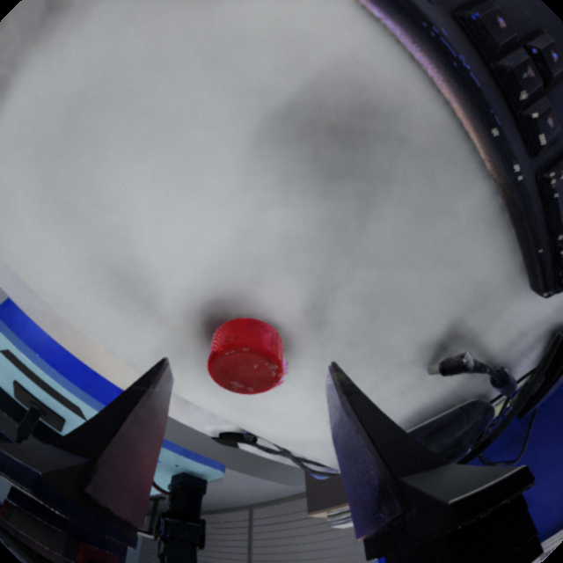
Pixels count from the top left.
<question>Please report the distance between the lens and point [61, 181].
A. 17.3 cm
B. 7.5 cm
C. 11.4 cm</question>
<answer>B.</answer>
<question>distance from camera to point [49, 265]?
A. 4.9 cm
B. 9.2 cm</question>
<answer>B.</answer>
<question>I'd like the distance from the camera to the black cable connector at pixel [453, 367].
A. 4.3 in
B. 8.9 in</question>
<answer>A.</answer>
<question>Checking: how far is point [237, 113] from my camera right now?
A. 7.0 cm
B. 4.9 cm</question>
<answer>A.</answer>
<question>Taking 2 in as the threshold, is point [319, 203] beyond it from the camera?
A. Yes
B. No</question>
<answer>A.</answer>
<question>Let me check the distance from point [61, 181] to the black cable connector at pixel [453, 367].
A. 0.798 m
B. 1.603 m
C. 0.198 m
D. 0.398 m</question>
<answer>C.</answer>
